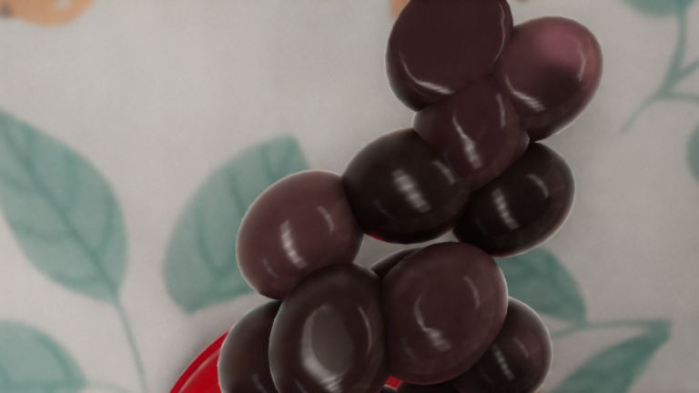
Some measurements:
| which farther point x=580, y=68 vs point x=104, y=318 | point x=104, y=318 |
| depth order point x=98, y=110 vs point x=326, y=261 - farther | point x=98, y=110 |
| real distance point x=104, y=318 to point x=228, y=30 (inches) | 2.8 |
